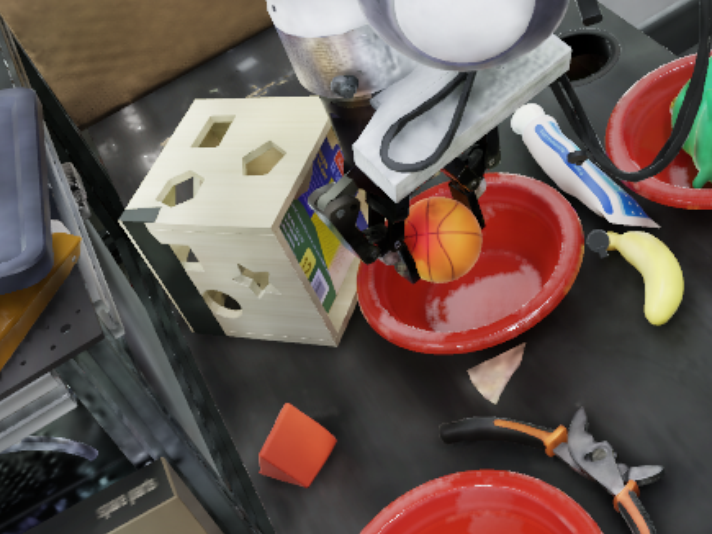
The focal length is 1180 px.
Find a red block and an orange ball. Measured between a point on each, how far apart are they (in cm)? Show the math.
Red block: at (297, 434), depth ~ 84.2 cm
Orange ball: at (431, 226), depth ~ 78.9 cm
Gap across the image ~ 17.7 cm
Depth gap = 84.2 - 78.9 = 5.3 cm
Total distance = sqrt(gap across the image**2 + depth gap**2) = sqrt(17.7**2 + 5.3**2) = 18.5 cm
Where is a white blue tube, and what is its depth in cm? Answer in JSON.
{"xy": [598, 187], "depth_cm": 91.4}
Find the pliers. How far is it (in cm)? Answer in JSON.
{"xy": [560, 443], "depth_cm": 78.9}
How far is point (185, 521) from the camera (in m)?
0.99
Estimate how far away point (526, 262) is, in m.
0.93
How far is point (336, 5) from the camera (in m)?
0.64
